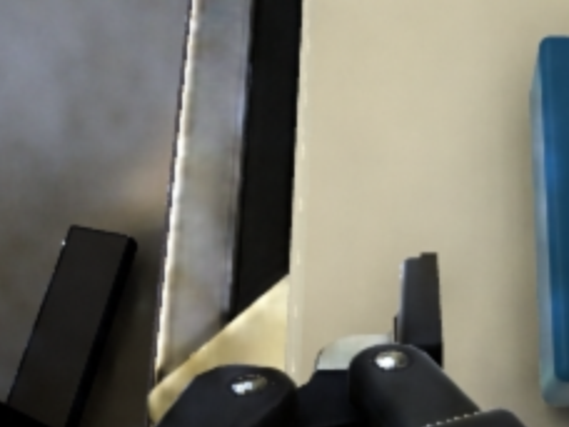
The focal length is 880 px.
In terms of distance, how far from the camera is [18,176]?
1245mm

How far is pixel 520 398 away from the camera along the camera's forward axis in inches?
7.00

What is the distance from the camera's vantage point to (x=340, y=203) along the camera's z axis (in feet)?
0.67

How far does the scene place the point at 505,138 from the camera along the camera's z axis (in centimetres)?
20.4

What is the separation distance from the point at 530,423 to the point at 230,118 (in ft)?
0.46

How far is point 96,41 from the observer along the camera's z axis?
1.32m

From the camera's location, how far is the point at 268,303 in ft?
0.80

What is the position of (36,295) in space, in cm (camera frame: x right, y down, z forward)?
(-29.6, 10.4, 116.8)

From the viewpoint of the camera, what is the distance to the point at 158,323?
0.25 meters

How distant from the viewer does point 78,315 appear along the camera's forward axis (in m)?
1.11

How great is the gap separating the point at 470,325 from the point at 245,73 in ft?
0.42

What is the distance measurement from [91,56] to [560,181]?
1201mm

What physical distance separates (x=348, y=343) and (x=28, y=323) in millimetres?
1073

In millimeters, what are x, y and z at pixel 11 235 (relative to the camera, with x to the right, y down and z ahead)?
(-334, 32, 1209)

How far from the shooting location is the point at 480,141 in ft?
0.67

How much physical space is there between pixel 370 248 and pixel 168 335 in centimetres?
7.5

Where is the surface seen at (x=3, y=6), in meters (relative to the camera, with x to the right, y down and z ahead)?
(-0.379, -0.286, 1.368)
